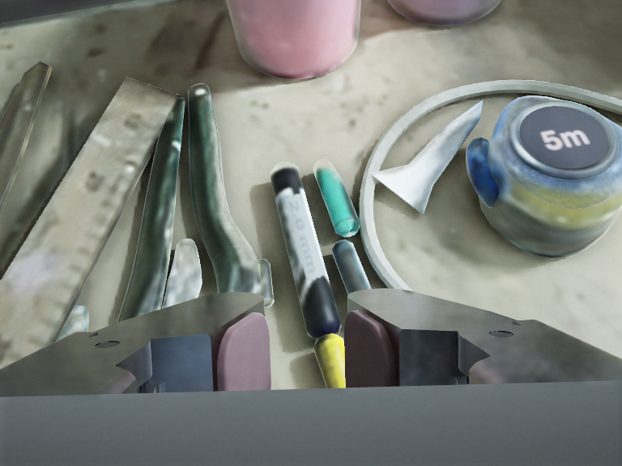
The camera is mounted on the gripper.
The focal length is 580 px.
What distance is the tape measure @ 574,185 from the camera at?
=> 27.7 centimeters
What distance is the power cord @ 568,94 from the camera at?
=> 35.3 centimeters
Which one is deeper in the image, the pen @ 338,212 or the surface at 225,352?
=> the pen @ 338,212
